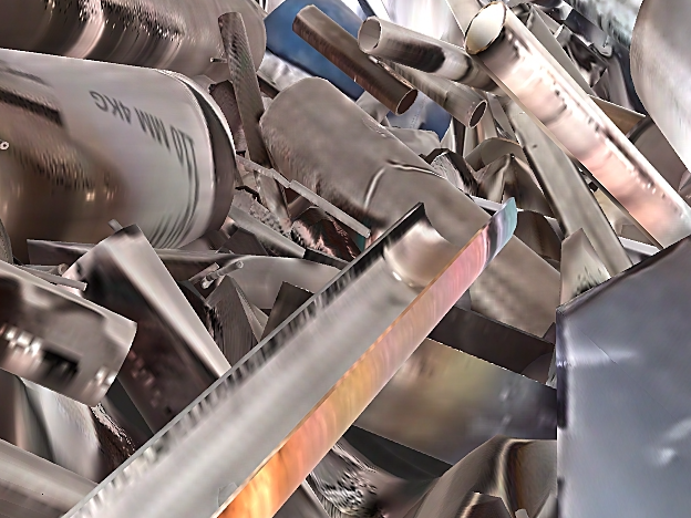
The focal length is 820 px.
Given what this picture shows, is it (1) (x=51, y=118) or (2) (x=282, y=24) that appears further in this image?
(2) (x=282, y=24)

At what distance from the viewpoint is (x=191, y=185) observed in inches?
19.97

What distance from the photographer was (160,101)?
496mm

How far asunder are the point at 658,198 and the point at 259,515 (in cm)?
26.2

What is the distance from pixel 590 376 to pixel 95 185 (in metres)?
0.272

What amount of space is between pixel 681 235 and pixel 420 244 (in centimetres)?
14.1

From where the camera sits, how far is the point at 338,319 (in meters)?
0.289

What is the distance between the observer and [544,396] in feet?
1.044

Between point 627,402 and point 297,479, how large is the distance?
142 mm

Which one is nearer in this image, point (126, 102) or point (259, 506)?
point (259, 506)

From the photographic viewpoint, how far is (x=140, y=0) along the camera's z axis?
0.596m

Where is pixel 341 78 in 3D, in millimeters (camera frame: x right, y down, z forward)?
(-5, -203, 910)

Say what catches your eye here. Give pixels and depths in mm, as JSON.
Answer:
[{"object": "long straight conduit", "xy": [553, 103], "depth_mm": 347}]

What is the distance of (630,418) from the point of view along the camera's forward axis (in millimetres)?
290

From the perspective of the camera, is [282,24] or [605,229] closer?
[605,229]

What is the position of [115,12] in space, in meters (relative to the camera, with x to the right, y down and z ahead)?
(-0.163, -0.175, 0.573)

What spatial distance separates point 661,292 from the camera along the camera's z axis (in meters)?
0.351

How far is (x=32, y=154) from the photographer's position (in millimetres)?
398
